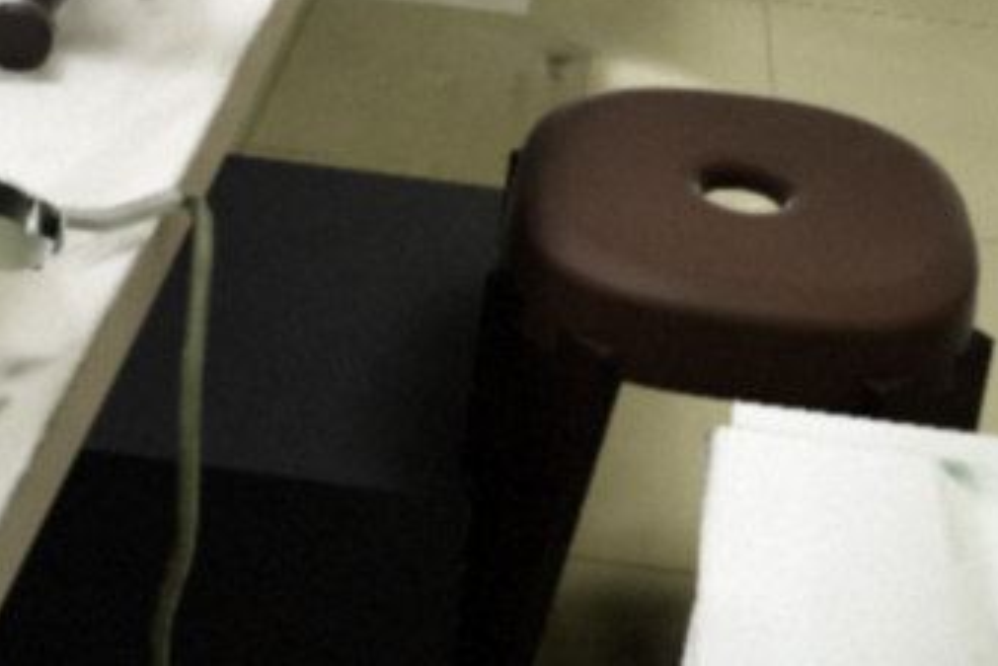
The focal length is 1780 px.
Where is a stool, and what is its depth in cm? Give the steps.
Position in the image: (584, 303)
Edges: (474, 373), (985, 388)
Size in the image = √((985 − 474)² + (388 − 373)²) = 511 px
Physical size ≈ 29.3 cm
Distance from the camera = focal length × physical size ÷ size in the image = 1780 × 29.3 ÷ 511 = 102.1 cm
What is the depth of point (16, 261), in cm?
34.1
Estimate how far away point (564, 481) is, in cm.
100.7
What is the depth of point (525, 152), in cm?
109.9
